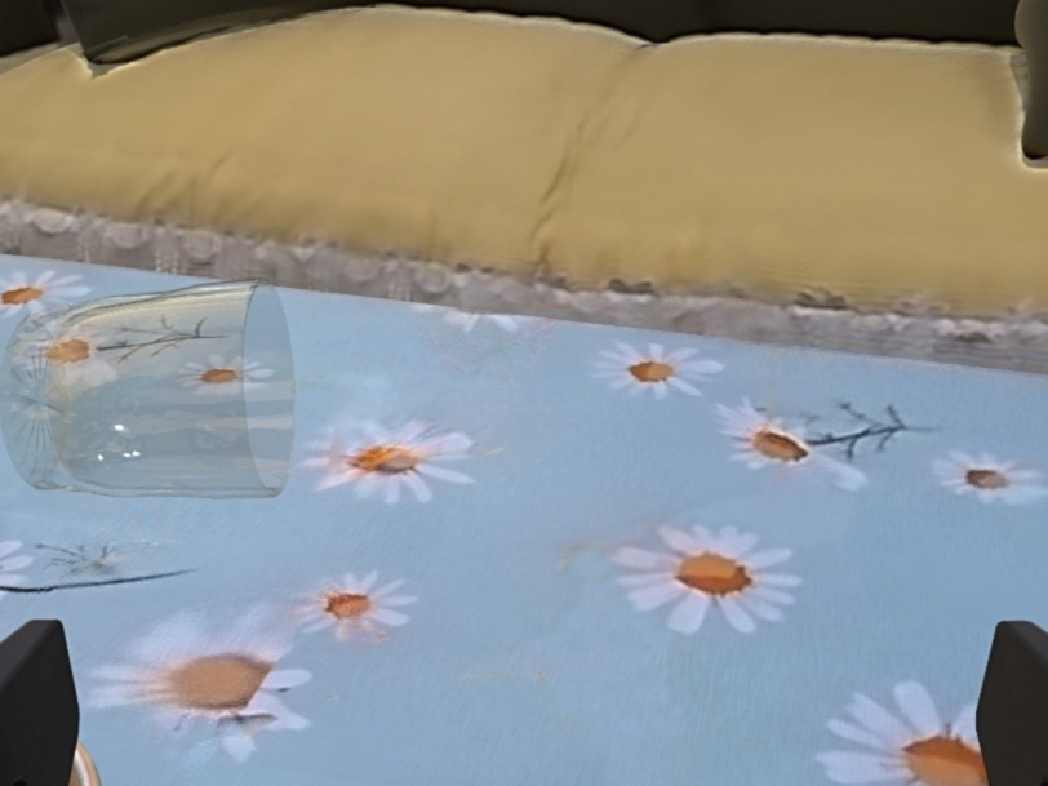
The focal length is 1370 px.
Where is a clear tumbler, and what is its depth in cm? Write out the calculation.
Location: (141, 425)
Edge pixels: (144, 293), (149, 496)
Size in pixels = √((149 − 144)² + (496 − 293)²) = 203 px
Actual size ≈ 7.2 cm
Depth = focal length × actual size ÷ size in pixels = 1370 × 7.2 ÷ 203 = 48.6 cm
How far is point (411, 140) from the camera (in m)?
1.05
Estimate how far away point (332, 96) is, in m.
1.15
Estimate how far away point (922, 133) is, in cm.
102.6
